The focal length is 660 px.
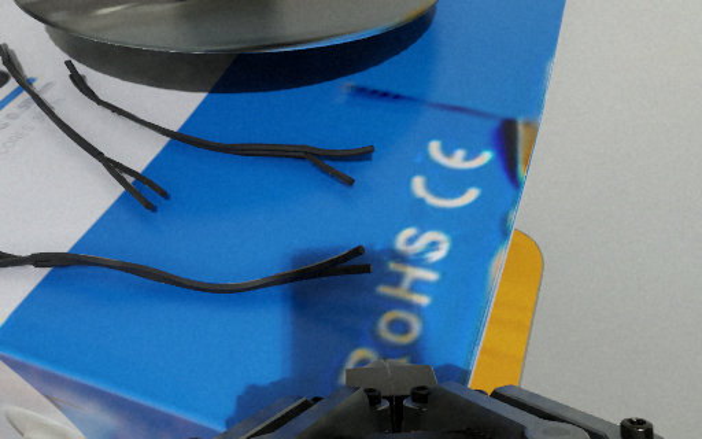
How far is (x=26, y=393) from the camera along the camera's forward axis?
0.281 m

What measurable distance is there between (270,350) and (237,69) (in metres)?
0.181

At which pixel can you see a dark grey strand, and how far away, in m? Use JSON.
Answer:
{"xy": [272, 151], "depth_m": 0.302}

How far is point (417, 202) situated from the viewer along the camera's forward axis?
0.282 meters

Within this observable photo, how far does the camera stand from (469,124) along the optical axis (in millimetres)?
318

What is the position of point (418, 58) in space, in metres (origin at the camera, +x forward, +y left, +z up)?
(0.358, -0.037, 0.088)

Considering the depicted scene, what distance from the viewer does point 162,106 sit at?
0.334 metres

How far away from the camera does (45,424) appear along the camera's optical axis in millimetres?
321

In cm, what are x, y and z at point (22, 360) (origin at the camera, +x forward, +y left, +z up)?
(23.2, 11.6, -5.0)

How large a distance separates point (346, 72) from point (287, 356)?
0.177 meters

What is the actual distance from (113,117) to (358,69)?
5.08 inches

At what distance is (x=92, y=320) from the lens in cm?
24.2

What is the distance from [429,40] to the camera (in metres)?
0.370

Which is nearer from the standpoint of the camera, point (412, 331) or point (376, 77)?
point (412, 331)

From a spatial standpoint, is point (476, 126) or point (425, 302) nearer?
point (425, 302)

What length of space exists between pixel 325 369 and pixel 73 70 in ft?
0.690

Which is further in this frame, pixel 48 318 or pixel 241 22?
pixel 241 22

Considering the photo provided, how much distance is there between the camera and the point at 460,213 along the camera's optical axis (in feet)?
0.907
